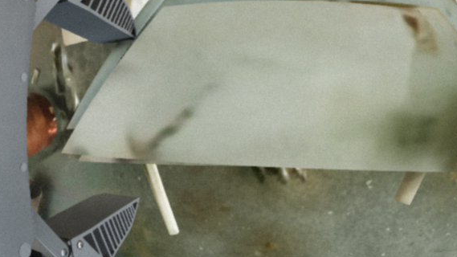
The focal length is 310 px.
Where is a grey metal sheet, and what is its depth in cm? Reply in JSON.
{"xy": [281, 112], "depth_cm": 14.6}
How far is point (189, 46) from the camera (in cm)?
14.4
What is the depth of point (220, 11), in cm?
13.9
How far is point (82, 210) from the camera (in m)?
0.14
